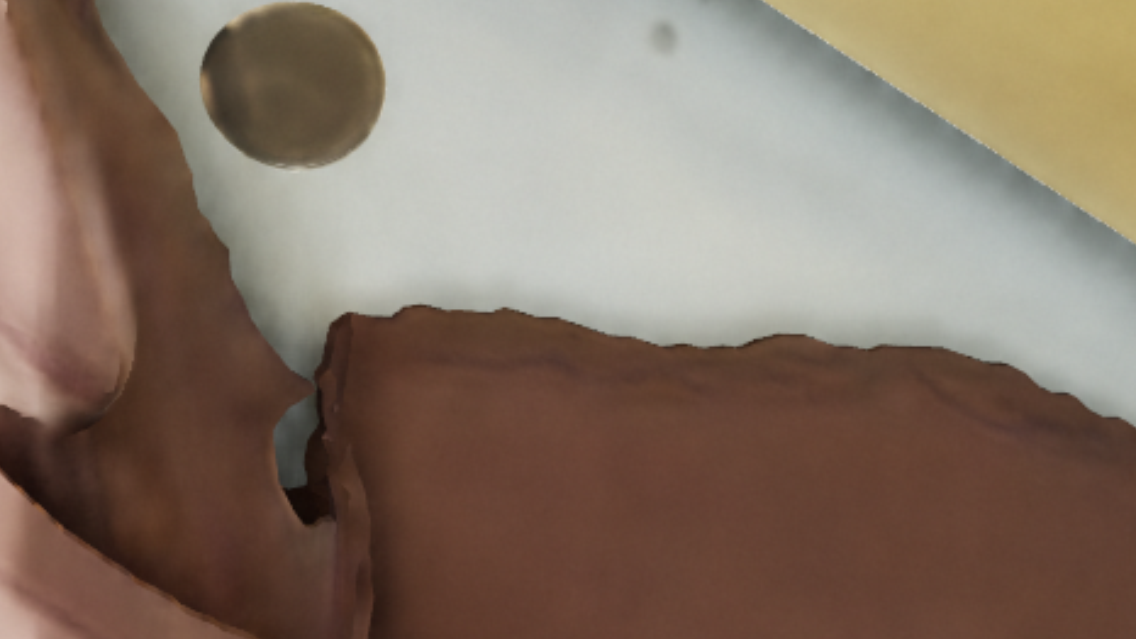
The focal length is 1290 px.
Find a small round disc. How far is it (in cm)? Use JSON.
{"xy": [262, 71], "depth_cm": 18.5}
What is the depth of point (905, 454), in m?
0.176
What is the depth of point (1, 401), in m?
0.135
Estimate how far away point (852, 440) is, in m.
0.177
